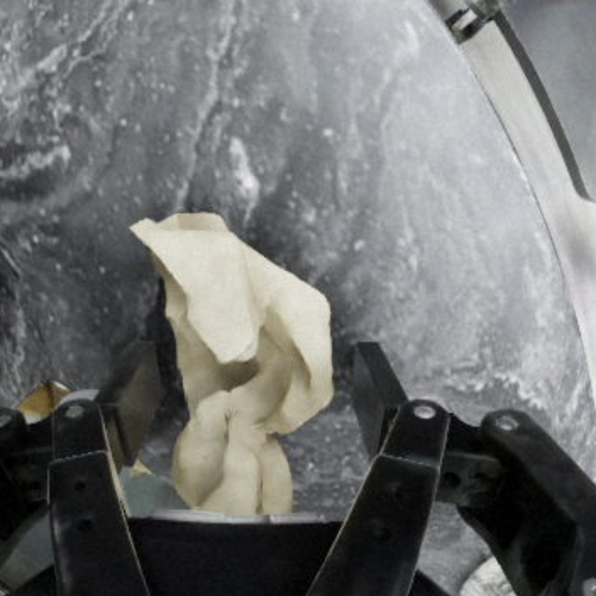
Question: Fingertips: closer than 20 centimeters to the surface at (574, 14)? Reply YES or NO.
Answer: NO

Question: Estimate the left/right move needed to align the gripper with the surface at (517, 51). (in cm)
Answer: right 16.8

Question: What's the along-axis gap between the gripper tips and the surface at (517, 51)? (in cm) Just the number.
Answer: 13.4

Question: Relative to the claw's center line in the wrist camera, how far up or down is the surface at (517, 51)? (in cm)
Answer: up 15.5

